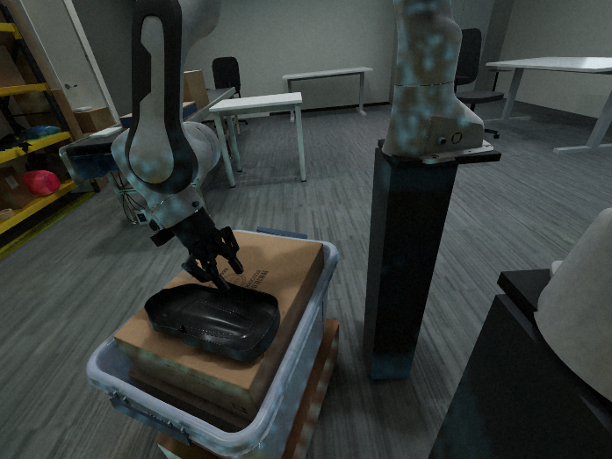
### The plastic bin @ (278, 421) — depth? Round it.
0.61 meters

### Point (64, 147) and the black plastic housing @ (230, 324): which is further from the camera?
Point (64, 147)

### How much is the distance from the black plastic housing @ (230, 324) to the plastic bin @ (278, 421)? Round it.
0.25 meters

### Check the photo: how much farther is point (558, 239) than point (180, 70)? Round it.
1.31 meters

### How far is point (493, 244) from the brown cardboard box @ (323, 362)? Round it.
1.32 meters

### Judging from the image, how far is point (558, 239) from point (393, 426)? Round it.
1.51 meters

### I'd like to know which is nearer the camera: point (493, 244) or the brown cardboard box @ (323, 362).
The brown cardboard box @ (323, 362)

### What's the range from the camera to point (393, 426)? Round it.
0.92 meters

